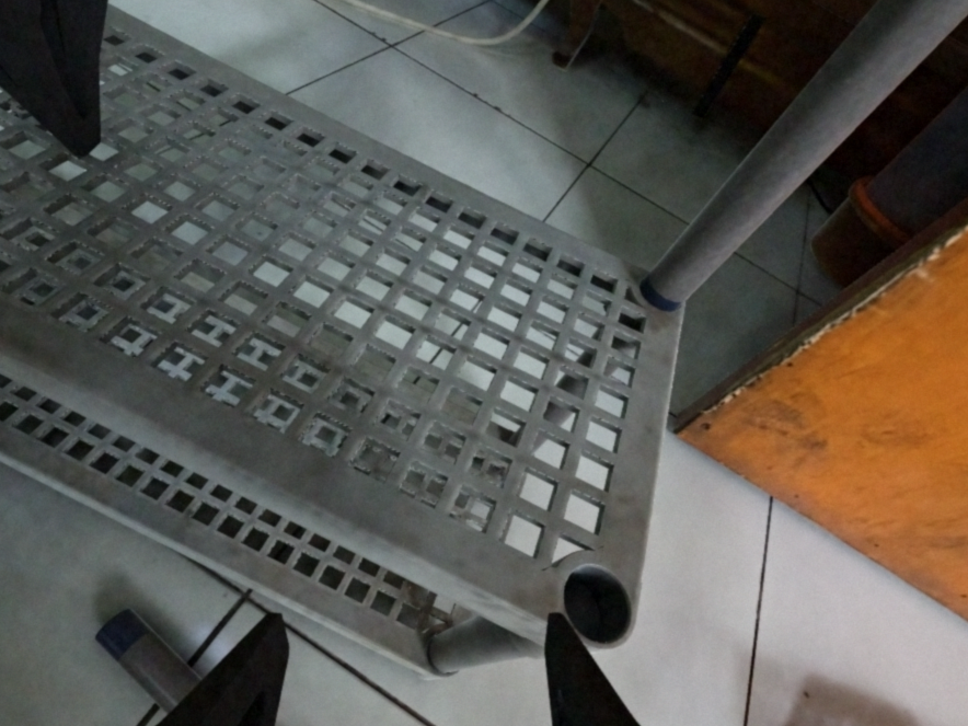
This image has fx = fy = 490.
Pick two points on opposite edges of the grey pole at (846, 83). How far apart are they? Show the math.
Real size ≈ 2.4 cm
Opposite edges: (824, 64), (875, 107)
Size in pixels = √((875 - 824)² + (107 - 64)²) = 67 px
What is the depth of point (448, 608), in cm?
39.7
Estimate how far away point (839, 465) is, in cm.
48.0
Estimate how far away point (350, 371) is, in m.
0.20
